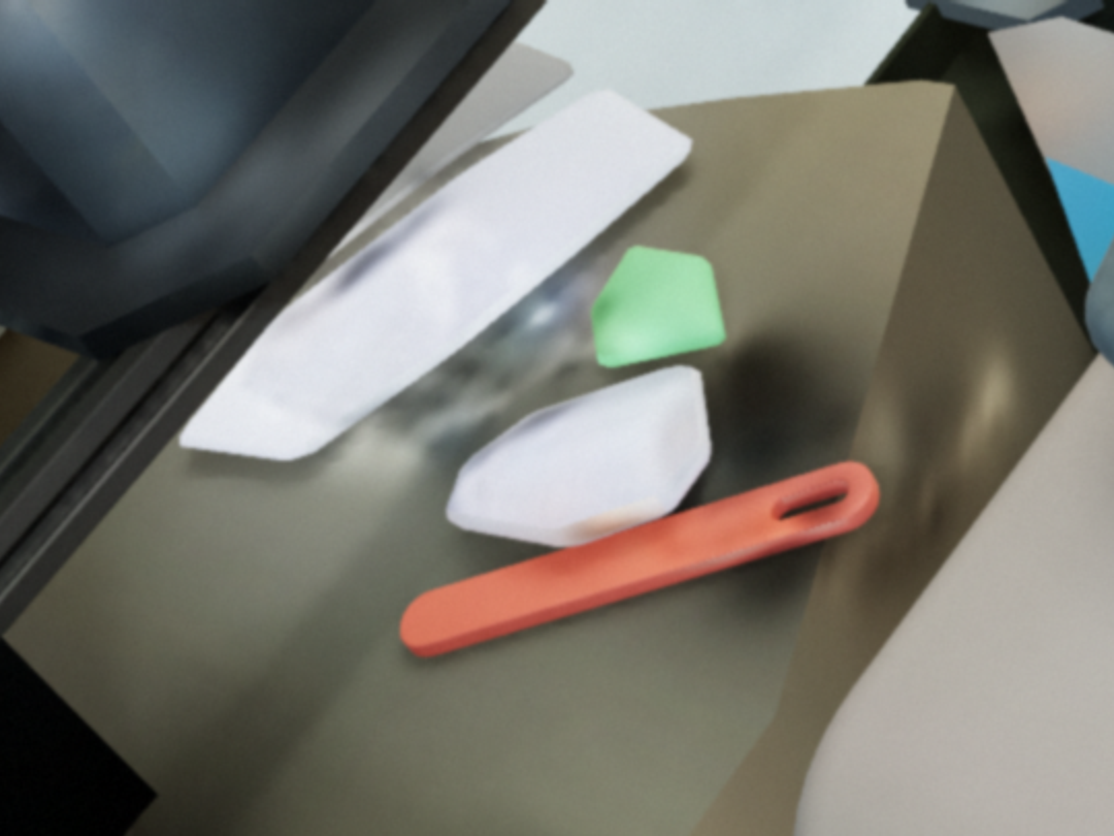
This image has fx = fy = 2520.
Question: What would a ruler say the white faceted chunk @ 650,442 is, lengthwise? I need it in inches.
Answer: Estimated 4 inches.

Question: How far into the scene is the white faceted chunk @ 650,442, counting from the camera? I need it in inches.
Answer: Maybe 32 inches.

